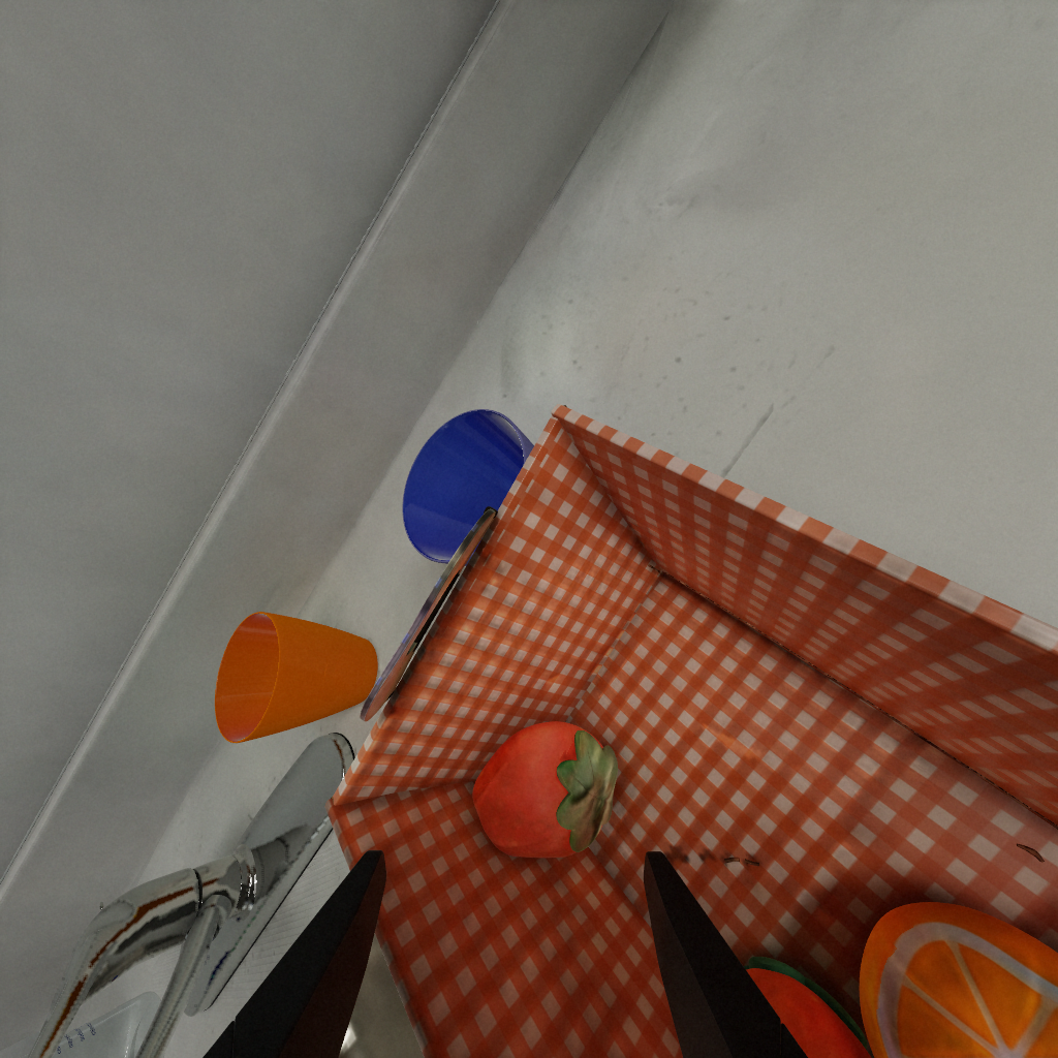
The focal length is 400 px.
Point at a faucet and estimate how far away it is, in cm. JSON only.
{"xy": [142, 914], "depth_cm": 24.1}
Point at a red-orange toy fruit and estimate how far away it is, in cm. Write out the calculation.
Location: (548, 775)
Edges: (473, 789), (613, 789)
Size in the image = 613 − 473 = 140 px
True size ≈ 5.9 cm
Distance = focal length × true size ÷ size in the image = 400 × 5.9 ÷ 140 = 16.9 cm
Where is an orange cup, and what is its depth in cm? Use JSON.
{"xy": [267, 673], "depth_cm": 29.0}
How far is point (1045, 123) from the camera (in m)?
0.170
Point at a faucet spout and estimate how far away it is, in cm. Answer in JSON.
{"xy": [164, 1024], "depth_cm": 20.1}
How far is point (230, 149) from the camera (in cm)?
22.3
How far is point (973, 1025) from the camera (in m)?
0.094
